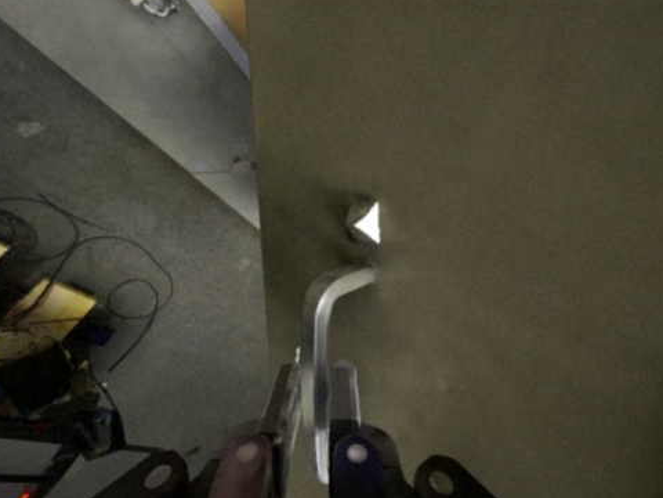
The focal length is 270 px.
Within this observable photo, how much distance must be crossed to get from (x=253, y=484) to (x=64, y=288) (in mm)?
1058

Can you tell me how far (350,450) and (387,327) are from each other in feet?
0.15

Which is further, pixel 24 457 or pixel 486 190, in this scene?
pixel 24 457

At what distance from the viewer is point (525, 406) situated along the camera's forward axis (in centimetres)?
7.2

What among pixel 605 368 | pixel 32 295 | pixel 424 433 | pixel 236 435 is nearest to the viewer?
pixel 605 368

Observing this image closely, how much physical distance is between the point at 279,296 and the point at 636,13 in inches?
6.65

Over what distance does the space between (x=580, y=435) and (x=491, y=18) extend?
4.06 inches

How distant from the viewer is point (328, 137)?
115mm

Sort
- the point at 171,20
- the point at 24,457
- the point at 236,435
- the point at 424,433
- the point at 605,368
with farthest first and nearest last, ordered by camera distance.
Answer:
the point at 24,457, the point at 171,20, the point at 424,433, the point at 236,435, the point at 605,368

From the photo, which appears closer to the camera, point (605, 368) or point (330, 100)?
point (605, 368)

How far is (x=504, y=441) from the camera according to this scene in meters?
0.08

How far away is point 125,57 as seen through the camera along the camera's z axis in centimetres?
47.7

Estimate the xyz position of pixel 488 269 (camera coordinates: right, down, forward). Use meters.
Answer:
(0.044, 0.006, 0.074)

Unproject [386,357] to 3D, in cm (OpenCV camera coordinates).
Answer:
(2.3, 4.4, 10.9)

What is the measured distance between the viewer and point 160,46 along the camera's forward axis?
387 mm

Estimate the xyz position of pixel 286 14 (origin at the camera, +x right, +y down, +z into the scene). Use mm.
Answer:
(-20, -106, 123)

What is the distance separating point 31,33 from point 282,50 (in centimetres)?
90.9

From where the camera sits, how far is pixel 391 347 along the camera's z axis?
10.6 cm

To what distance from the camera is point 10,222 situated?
790 millimetres

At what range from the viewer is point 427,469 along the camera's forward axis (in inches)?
2.50

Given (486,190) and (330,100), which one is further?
(330,100)

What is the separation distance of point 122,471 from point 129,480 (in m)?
0.54

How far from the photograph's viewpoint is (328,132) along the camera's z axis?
0.375 feet
